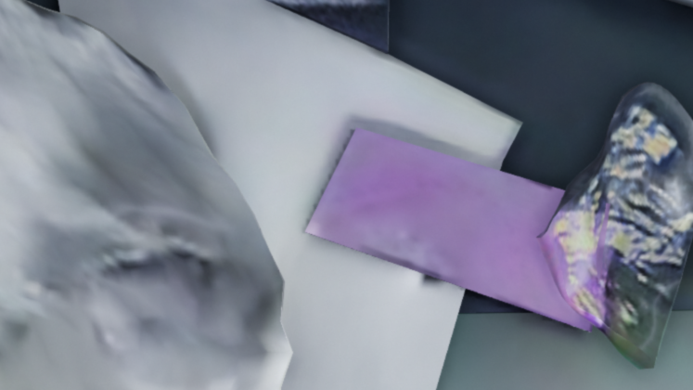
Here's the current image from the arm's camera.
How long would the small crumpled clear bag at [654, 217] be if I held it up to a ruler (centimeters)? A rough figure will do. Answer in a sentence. In real life, the small crumpled clear bag at [654, 217] is about 11 cm long.
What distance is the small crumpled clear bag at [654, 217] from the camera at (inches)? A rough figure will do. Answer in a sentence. Seen from the camera, the small crumpled clear bag at [654, 217] lies at a depth of 20 in.
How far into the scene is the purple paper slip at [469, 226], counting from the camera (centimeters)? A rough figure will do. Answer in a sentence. The purple paper slip at [469, 226] lies at roughly 50 cm from the camera.
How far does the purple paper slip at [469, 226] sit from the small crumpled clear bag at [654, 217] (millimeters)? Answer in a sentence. The distance of the small crumpled clear bag at [654, 217] from the purple paper slip at [469, 226] is about 86 mm.
